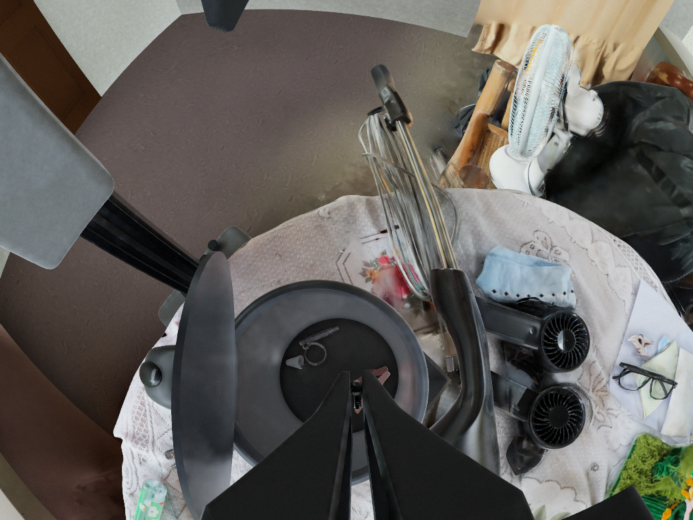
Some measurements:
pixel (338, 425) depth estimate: 6.5 cm
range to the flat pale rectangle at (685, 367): 31.2 cm
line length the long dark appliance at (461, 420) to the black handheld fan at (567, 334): 19.5 cm
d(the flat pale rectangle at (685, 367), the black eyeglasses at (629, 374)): 17.0 cm
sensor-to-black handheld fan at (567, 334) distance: 33.3 cm
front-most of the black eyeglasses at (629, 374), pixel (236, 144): the black eyeglasses at (629, 374)
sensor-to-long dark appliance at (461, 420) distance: 26.4 cm
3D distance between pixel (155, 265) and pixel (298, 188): 83.5 cm
